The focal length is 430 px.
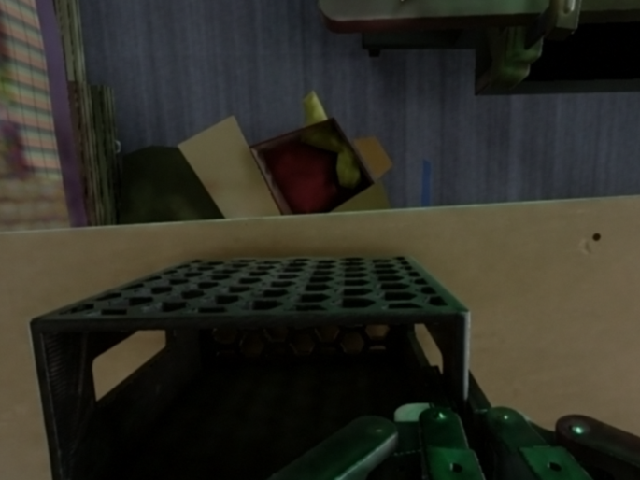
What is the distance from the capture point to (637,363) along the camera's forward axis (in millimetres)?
257

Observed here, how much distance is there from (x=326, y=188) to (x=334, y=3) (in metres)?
0.718

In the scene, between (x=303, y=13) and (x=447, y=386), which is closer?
(x=447, y=386)

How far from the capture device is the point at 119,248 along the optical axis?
0.919ft

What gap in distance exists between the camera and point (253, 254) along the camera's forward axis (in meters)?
0.273

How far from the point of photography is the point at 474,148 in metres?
1.081

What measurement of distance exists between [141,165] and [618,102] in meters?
1.188

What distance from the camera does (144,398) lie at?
196 millimetres

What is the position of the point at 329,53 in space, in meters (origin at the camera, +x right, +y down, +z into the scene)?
(0.030, -0.451, 1.094)

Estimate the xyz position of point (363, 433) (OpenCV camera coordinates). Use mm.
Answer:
(12, 52, 110)

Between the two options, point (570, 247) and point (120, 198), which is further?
point (120, 198)

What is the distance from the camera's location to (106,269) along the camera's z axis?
11.11 inches

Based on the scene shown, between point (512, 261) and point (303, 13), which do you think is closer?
point (512, 261)

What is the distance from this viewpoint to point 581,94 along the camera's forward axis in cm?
104.4

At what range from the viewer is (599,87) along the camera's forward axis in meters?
0.465

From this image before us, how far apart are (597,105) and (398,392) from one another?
1139 millimetres

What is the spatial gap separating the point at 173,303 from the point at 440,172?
102.7 cm

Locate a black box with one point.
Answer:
(143,459)
